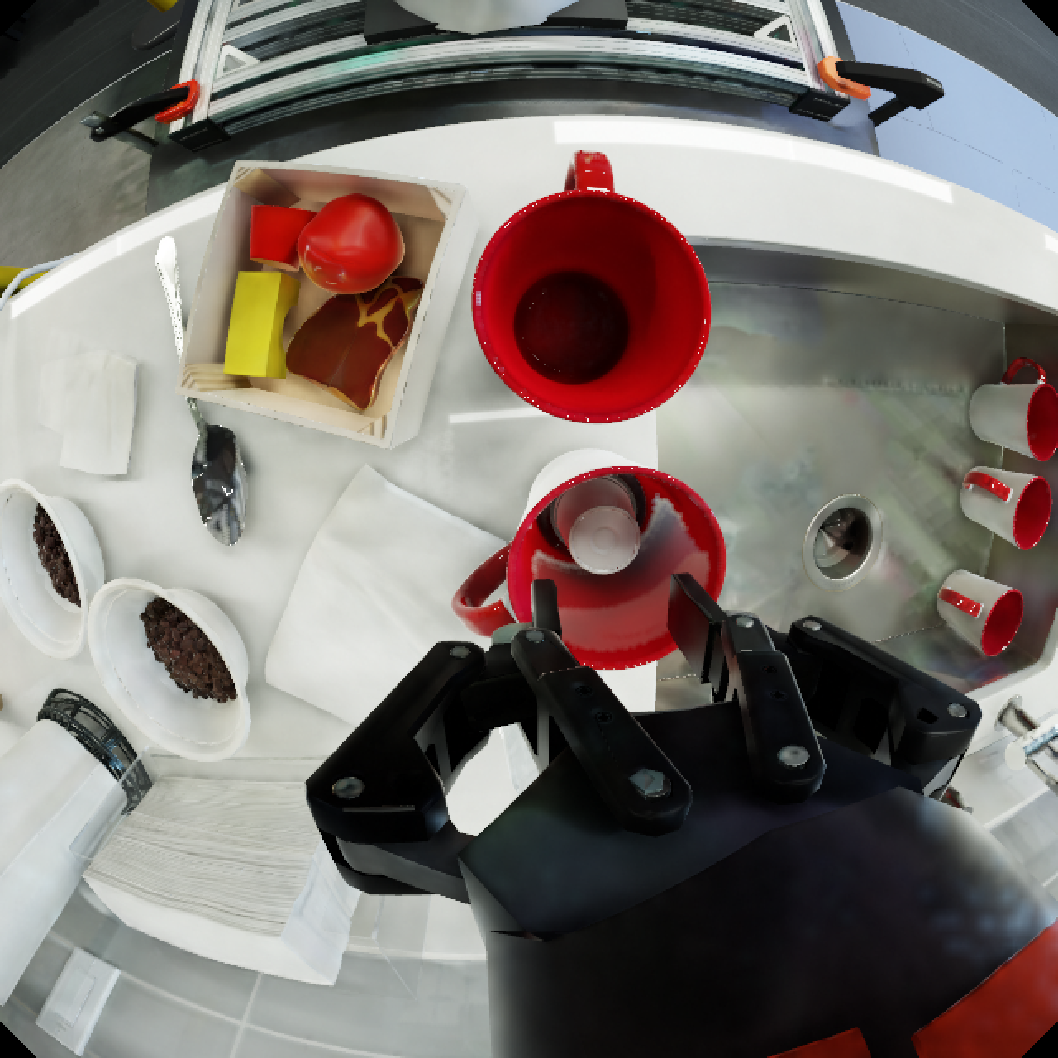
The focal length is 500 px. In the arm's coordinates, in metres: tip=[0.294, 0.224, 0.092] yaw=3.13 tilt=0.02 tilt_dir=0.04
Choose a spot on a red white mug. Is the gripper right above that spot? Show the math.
Red white mug: at (592, 318)
Spot straight below the gripper: (583, 528)
Gap right in the image ≈ 0.012 m
Gap up in the image ≈ 0.109 m
Image right, in the arm's axes = (cos(yaw), sin(yaw)) = (cos(3.13), sin(3.13)) = (-1.000, 0.012)
Image up, in the arm's axes = (-sin(yaw), cos(yaw)) = (-0.012, -1.000)
Move = gap right * image right + gap up * image up = 0.012 * (-1.000, 0.012) + 0.109 * (-0.012, -1.000) = (-0.013, -0.109) m
New position = tip + move = (0.294, 0.224) + (-0.013, -0.109) = (0.281, 0.115) m
Length of the move = sqrt((-0.013)^2 + (-0.109)^2) = 0.110 m
Lined up (within 0.02 m)? 0.110 >= 0.02, so no
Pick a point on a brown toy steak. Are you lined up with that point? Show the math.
Brown toy steak: at (319, 346)
Spot straight below the gripper: (583, 528)
Gap right in the image ≈ -0.143 m
Gap up in the image ≈ 0.102 m
Image right, in the arm's axes = (cos(yaw), sin(yaw)) = (cos(3.13), sin(3.13)) = (-1.000, 0.012)
Image up, in the arm's axes = (-sin(yaw), cos(yaw)) = (-0.012, -1.000)
Move = gap right * image right + gap up * image up = -0.143 * (-1.000, 0.012) + 0.102 * (-0.012, -1.000) = (0.142, -0.104) m
New position = tip + move = (0.294, 0.224) + (0.142, -0.104) = (0.436, 0.120) m
Length of the move = sqrt(0.142^2 + (-0.104)^2) = 0.176 m
Lined up (within 0.02 m)? 0.176 >= 0.02, so no
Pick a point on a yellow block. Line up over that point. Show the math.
Yellow block: at (260, 352)
Spot straight below the gripper: (583, 528)
Gap right in the image ≈ -0.173 m
Gap up in the image ≈ 0.102 m
Image right, in the arm's axes = (cos(yaw), sin(yaw)) = (cos(3.13), sin(3.13)) = (-1.000, 0.012)
Image up, in the arm's axes = (-sin(yaw), cos(yaw)) = (-0.012, -1.000)
Move = gap right * image right + gap up * image up = -0.173 * (-1.000, 0.012) + 0.102 * (-0.012, -1.000) = (0.172, -0.104) m
New position = tip + move = (0.294, 0.224) + (0.172, -0.104) = (0.466, 0.120) m
Length of the move = sqrt(0.172^2 + (-0.104)^2) = 0.201 m
Lined up already (within 0.02 m)? 0.201 >= 0.02, so no
